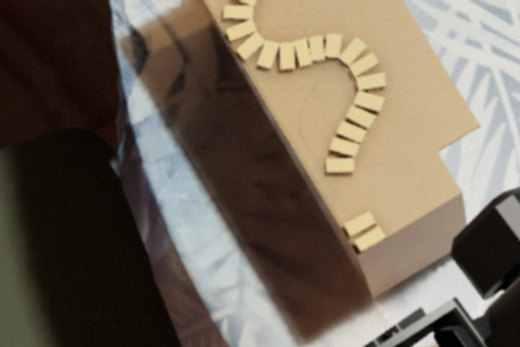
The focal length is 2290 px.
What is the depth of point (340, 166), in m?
1.546
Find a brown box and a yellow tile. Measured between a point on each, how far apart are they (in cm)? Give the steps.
Brown box: pixel (421, 111), depth ≈ 155.2 cm
Yellow tile: pixel (262, 62), depth ≈ 157.0 cm
Difference across the image ≈ 11.3 cm
Depth difference = 157.0 − 155.2 = 1.8 cm
Straight-line distance = √(difference across the image² + depth difference²) = √(11.3² + 1.8²) = 11.4 cm
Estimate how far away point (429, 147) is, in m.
1.545
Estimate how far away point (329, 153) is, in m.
1.555
